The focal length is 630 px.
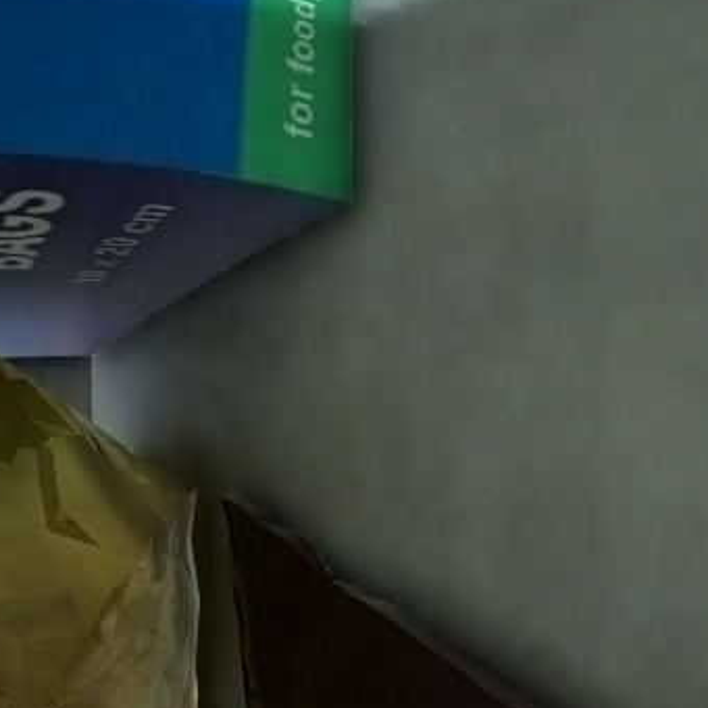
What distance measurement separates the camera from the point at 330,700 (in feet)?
0.273

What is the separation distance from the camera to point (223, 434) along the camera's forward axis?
0.138m

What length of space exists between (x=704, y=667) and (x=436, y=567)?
0.131 ft

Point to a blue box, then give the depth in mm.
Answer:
(61, 194), 86 mm

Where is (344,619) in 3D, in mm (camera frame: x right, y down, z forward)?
(-2, 40, 88)

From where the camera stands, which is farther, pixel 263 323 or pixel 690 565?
pixel 263 323

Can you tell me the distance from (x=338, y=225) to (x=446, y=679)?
0.238 ft

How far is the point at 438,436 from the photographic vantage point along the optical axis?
3.24 inches

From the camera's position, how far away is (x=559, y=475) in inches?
2.60

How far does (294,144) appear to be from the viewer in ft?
0.311

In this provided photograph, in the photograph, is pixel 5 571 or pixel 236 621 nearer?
pixel 5 571

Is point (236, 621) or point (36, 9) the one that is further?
point (236, 621)

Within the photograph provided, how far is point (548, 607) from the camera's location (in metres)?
0.065

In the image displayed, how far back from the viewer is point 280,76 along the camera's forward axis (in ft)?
0.310

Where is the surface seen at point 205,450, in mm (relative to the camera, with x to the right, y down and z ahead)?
(-36, 22, 147)

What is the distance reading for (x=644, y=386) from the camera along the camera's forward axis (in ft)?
0.192

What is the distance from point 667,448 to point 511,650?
33 mm
